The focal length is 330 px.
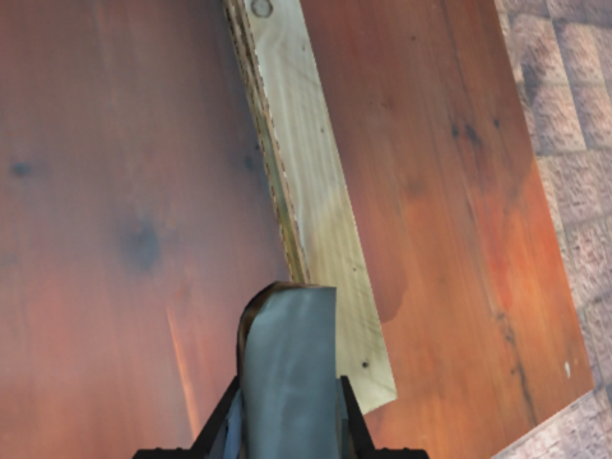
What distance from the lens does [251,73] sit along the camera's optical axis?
0.276 m

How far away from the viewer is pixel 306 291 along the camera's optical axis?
0.634ft

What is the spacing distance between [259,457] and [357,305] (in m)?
0.128

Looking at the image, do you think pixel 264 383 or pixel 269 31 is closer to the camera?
pixel 264 383

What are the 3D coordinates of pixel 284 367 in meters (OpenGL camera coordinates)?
(-0.011, -0.076, -0.179)

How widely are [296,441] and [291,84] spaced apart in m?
0.254

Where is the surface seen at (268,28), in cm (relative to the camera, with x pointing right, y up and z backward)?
(-3.1, 16.7, -27.1)

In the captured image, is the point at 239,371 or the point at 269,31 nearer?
the point at 239,371

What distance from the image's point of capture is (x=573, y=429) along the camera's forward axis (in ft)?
4.855

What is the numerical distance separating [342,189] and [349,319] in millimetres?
107

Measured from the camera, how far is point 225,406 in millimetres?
160

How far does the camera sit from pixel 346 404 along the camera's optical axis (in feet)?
0.526

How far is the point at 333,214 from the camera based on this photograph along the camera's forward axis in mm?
267

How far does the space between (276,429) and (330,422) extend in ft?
0.111

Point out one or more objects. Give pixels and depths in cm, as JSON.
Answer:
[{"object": "pine plank", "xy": [244, 40], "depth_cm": 27.7}]

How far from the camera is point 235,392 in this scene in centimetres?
17.3

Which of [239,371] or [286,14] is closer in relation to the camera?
[239,371]

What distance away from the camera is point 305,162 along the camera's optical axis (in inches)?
10.43
